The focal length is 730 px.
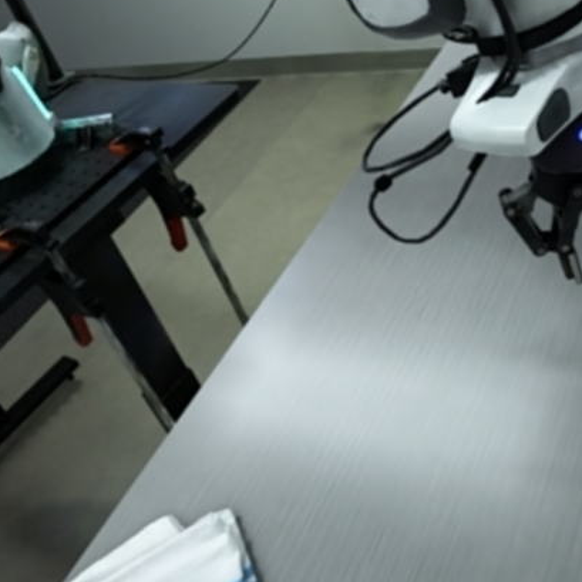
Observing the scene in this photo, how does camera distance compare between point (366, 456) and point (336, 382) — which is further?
point (336, 382)

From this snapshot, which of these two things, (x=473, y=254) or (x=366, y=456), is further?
(x=473, y=254)

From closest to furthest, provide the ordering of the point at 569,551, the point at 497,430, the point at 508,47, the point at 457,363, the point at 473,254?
the point at 508,47 < the point at 569,551 < the point at 497,430 < the point at 457,363 < the point at 473,254

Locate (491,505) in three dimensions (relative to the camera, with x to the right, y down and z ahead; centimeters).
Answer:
(15.0, 16.1, 52.5)

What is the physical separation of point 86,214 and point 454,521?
0.600 m

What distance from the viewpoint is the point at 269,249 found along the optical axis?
254.5cm

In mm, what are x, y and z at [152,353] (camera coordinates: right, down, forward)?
(-211, 98, 1127)

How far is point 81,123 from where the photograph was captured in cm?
105.2

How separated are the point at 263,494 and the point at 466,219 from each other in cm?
38.9

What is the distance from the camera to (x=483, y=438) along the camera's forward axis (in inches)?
22.56

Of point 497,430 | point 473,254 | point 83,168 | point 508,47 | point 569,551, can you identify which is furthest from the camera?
point 83,168

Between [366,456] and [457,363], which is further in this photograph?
[457,363]

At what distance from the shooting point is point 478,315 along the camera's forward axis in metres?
0.683

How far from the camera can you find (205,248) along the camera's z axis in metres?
1.045

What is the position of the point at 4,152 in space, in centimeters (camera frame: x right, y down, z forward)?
(-35.5, -17.0, 94.7)

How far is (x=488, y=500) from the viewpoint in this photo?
0.529m

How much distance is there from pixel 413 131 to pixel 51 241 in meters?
0.484

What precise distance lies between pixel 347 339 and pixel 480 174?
0.964 feet

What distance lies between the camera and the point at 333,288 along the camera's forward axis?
78.0 cm

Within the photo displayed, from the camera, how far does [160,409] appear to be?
3.329ft

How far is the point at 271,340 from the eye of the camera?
0.744m

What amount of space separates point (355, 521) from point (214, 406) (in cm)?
20.2

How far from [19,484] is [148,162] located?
4.548ft
